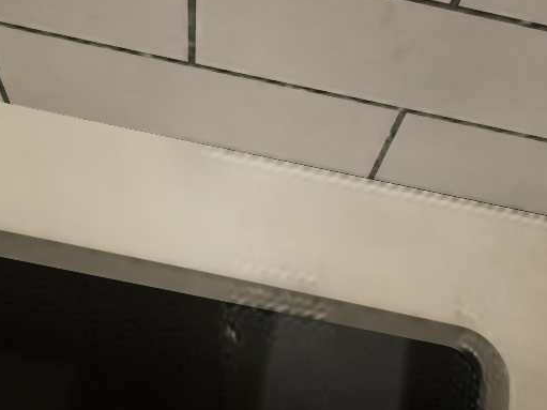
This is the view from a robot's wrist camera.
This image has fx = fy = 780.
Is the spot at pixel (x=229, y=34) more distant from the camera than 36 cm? No.
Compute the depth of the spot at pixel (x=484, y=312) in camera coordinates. Approximately 19.8 cm.
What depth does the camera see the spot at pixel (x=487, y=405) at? Approximately 18.4 cm.
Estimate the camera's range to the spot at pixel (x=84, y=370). Approximately 17.9 cm.
